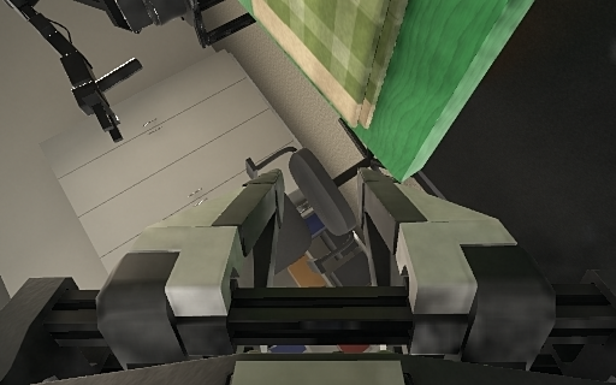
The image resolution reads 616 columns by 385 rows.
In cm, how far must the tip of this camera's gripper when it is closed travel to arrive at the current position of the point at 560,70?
13.6

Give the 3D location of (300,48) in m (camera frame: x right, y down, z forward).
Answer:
(-0.005, -0.090, 0.224)

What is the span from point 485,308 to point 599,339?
0.111ft

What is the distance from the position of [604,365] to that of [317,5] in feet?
0.581

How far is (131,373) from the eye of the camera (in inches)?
2.44

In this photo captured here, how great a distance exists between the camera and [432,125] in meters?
0.170

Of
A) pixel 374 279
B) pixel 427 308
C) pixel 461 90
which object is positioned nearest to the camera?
pixel 427 308

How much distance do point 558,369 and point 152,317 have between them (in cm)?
11.0

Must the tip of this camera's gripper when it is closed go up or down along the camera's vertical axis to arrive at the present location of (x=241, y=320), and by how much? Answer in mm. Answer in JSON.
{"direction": "down", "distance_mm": 38}

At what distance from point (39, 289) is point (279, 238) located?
1.946 metres

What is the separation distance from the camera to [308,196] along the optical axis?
2.001m

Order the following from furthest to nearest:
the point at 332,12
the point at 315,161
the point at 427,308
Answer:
the point at 315,161 > the point at 332,12 > the point at 427,308

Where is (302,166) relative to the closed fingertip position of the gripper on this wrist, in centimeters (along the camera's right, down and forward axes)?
(-3.2, -11.8, 158.6)

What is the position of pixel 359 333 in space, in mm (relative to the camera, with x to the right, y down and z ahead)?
(12, 33, 85)

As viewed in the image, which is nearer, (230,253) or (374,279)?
(230,253)

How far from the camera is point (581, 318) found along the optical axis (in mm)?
78

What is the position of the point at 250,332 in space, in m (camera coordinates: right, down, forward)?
(-0.014, 0.034, 0.087)

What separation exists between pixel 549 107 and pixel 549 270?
13.8cm

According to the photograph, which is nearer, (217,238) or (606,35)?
(217,238)

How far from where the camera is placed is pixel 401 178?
0.740 ft

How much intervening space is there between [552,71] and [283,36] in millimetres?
156

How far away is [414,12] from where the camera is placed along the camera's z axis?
140 millimetres

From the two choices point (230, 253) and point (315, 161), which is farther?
point (315, 161)

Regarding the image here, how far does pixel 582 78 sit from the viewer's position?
0.578ft

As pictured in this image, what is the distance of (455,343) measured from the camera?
82 mm

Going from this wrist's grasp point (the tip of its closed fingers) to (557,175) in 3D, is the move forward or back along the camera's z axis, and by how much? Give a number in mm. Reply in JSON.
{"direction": "forward", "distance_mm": 53}

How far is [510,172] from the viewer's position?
0.251 metres
